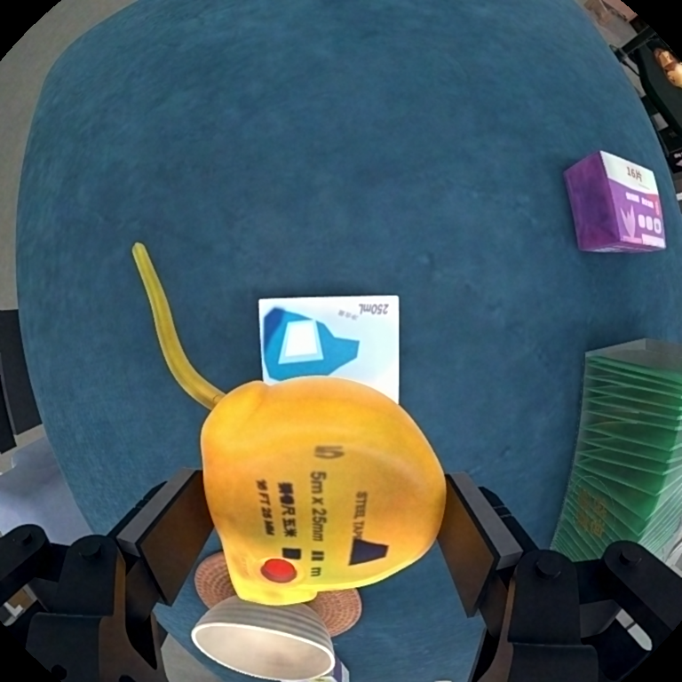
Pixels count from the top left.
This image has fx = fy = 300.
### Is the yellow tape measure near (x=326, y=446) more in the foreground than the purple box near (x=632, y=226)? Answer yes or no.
Yes

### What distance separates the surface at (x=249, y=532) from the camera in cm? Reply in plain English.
Its depth is about 6.4 cm.

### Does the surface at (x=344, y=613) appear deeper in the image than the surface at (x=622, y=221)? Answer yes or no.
Yes

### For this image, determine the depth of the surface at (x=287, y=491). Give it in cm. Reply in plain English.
It's 6.2 cm away.

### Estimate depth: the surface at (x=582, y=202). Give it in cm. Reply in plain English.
It's about 15.1 cm away.

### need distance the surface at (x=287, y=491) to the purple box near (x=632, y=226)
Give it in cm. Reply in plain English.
It's about 24.1 cm.

